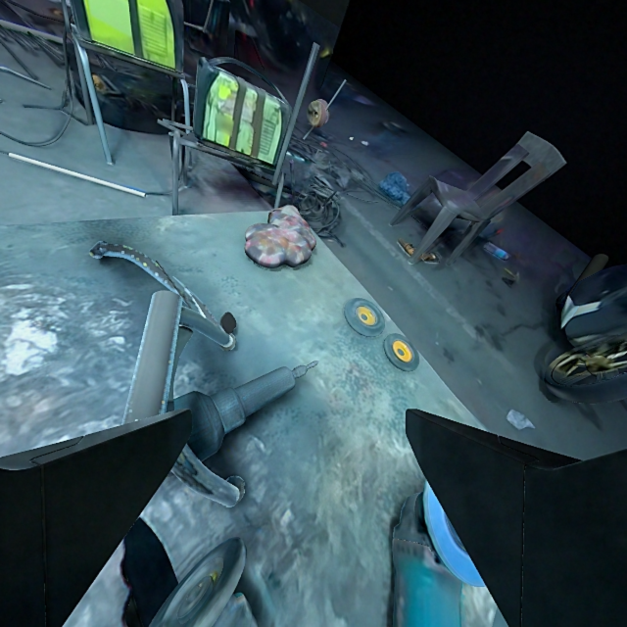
The camera's distance to the mottled pink cloth near (277, 241) comes out to 48.8 centimeters.
The vector from the mottled pink cloth near (277, 241) to the yellow centred grinding disc near (373, 322) has a length of 25.7 centimeters.
A straight line from the spot at pixel (539, 409) to the spot at pixel (156, 556) would be 185.6 centimeters long.
The spot at pixel (399, 304) sits deeper in the scene than the spot at pixel (260, 399), by 116.4 centimeters.
